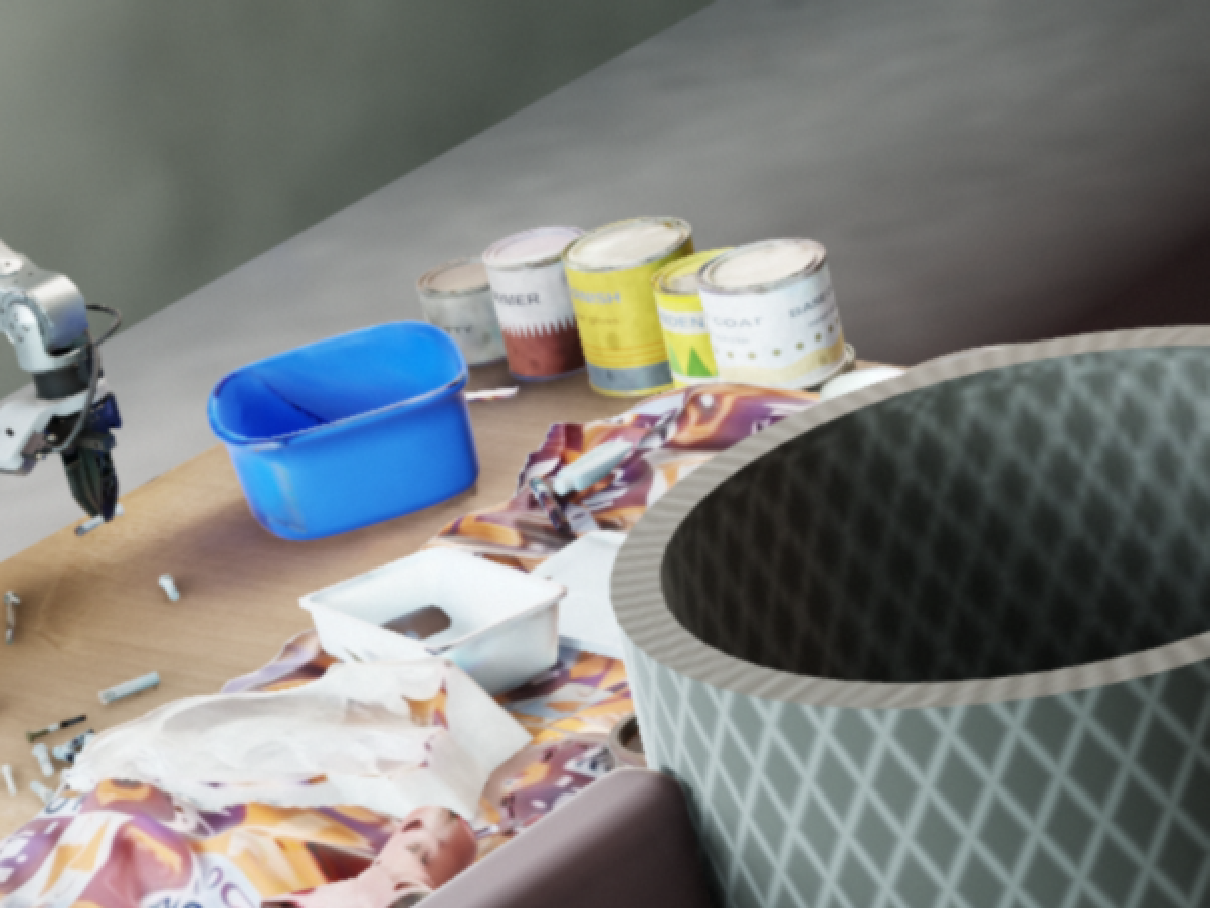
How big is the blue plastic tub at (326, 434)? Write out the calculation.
Physical size ≈ 19.2 cm
Edges: (233, 465), (465, 398)
Size in the image = √((465 - 233)² + (465 - 398)²) = 241 px
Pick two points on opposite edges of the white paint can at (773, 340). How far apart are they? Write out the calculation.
Physical size ≈ 10.1 cm
Edges: (713, 355), (839, 325)
Size in the image = √((839 - 713)² + (355 - 325)²) = 130 px
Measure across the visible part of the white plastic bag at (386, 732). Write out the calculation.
Physical size ≈ 29.8 cm
Edges: (128, 722), (534, 738)
Size in the image = √((534 - 128)² + (738 - 722)²) = 406 px
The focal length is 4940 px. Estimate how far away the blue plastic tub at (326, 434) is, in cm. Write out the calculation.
Depth = focal length · physical size / size in the image = 4940 · 19.2 / 241 = 393.6 cm
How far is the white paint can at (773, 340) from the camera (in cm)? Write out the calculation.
Depth = focal length · physical size / size in the image = 4940 · 10.1 / 130 = 383.8 cm
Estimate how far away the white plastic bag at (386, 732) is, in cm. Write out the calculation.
Depth = focal length · physical size / size in the image = 4940 · 29.8 / 406 = 362.6 cm
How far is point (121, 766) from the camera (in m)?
3.481
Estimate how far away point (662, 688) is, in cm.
276.0
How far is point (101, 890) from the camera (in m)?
3.349
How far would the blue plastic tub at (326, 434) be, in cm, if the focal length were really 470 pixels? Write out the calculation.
Depth = focal length · physical size / size in the image = 470 · 19.2 / 241 = 37.4 cm
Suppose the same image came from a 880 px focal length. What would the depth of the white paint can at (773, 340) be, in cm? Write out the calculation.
Depth = focal length · physical size / size in the image = 880 · 10.1 / 130 = 68.4 cm
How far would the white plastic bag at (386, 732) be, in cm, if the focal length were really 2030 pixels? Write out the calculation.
Depth = focal length · physical size / size in the image = 2030 · 29.8 / 406 = 149.0 cm
